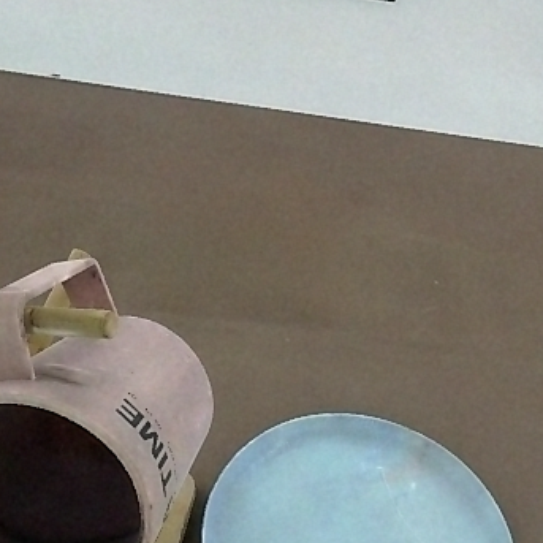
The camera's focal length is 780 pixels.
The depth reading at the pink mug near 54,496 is 32.5 centimeters.
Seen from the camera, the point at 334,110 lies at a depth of 80.7 centimeters.
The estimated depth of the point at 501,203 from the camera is 72.2 centimeters.
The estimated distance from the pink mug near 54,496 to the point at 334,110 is 56.7 centimeters.
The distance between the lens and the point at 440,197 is 71.9 centimeters.
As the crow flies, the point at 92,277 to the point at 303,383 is 24.8 centimeters.
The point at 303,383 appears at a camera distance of 54.3 centimeters.
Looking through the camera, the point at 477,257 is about 66.3 centimeters away.
